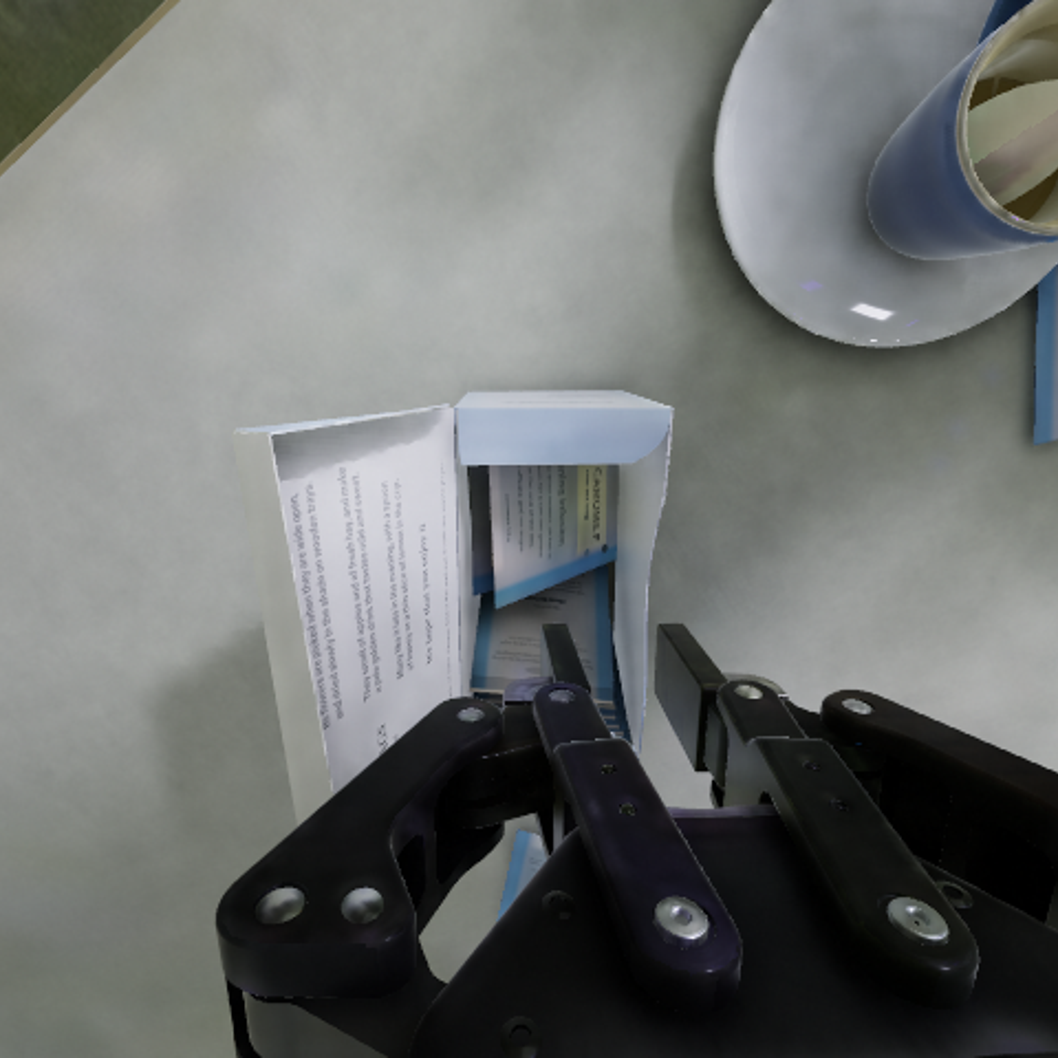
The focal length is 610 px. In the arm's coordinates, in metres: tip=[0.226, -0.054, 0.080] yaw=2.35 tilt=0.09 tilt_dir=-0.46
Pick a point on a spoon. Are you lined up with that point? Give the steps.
Spoon: at (1023, 115)
Where the gripper would land: (585, 551)
Offset right in the picture ≈ 0.127 m
Offset up in the picture ≈ 0.150 m
Picture right, in the arm's axes = (cos(yaw), sin(yaw)) = (cos(2.35), sin(2.35)) = (-0.703, 0.711)
Picture up, in the arm's axes = (-sin(yaw), cos(yaw)) = (-0.711, -0.703)
Move = offset right × picture right + offset up × picture up = 0.127 × (-0.703, 0.711) + 0.150 × (-0.711, -0.703) = (-0.196, -0.015) m
New position = tip + move = (0.226, -0.054) + (-0.196, -0.015) = (0.030, -0.069) m
Length of the move = √((-0.196)² + (-0.015)²) = 0.197 m
Lined up (within 0.02 m)? 0.197 ≥ 0.02, so no
